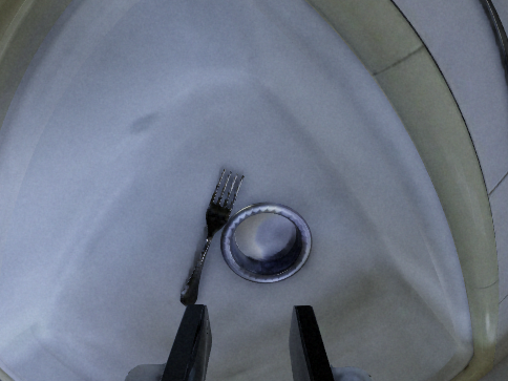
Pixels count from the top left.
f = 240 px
Q1. Alignment to the spot at pixel x=56, y=55, two components please: lateral and vertical.
(A) right by 10.3 centimetres; down by 12.0 centimetres
(B) right by 10.3 centimetres; up by 12.0 centimetres
(C) left by 10.3 centimetres; down by 12.0 centimetres
(D) left by 10.3 centimetres; up by 12.0 centimetres
A1. (D)

Q2. State whether the spot at pixel x=166, y=314 appears left or right of the gripper.
(A) left
(B) right
A2. (A)

Q3. Please report the distance between the fingertips and the spot at pixel x=377, y=163.
(A) 3.0 centimetres
(B) 10.9 centimetres
(C) 20.7 centimetres
(D) 5.8 centimetres
A3. (B)

